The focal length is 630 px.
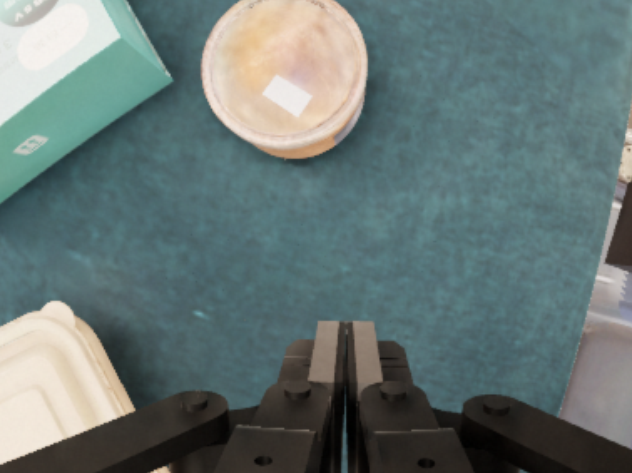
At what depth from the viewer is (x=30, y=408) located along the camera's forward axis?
309 mm

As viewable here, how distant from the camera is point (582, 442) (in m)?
0.092

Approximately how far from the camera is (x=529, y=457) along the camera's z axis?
91 mm

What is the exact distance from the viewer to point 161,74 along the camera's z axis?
35.5cm

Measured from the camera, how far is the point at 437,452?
8.3 cm

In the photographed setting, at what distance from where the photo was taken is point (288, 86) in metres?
0.303

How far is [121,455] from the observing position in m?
0.090

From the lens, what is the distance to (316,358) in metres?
0.130

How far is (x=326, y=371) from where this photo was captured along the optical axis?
12.3 centimetres
